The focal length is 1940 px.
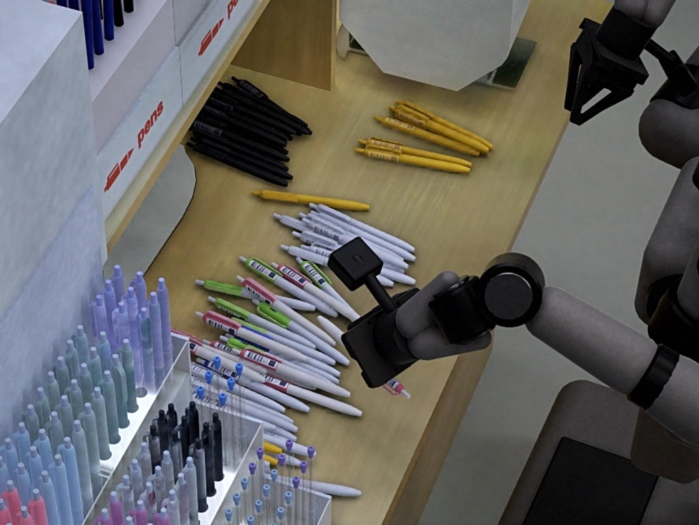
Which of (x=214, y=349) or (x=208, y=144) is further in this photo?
(x=208, y=144)

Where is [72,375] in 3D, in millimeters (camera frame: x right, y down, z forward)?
(-254, 103, 1773)

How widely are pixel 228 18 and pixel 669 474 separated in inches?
33.58

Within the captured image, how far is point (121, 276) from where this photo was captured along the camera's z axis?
182.2cm

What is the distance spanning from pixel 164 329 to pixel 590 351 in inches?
16.08

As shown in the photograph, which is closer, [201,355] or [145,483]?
[145,483]

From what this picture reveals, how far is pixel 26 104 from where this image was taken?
5.176 ft

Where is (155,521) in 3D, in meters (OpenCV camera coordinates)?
(-0.176, 0.235, 1.757)

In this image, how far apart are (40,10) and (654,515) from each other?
1393 millimetres

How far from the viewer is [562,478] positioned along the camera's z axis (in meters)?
2.737

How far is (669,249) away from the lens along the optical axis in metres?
2.190

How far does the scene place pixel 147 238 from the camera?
2.304 metres

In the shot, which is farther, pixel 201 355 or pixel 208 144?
pixel 208 144

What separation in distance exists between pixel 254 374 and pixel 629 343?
1.569 feet

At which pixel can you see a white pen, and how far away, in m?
(331, 351), 2.183 m

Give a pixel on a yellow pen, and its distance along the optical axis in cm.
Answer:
[410,152], 240.6 cm

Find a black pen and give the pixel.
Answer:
(269, 153)

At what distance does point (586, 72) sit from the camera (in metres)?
2.213

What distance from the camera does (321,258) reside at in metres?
2.279

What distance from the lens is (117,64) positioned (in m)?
1.815
